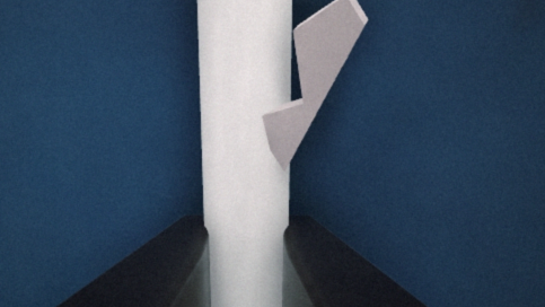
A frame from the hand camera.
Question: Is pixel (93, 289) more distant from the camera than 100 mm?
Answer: No.

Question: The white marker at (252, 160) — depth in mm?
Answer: Around 76 mm.

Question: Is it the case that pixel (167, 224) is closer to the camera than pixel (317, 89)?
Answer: No.

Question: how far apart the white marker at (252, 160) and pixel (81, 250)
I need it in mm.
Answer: Around 46 mm.

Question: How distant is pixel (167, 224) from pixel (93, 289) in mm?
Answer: Around 43 mm.

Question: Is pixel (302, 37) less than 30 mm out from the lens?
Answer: No.

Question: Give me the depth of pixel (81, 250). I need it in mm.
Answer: Around 107 mm.

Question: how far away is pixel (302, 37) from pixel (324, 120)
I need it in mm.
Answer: Around 33 mm.

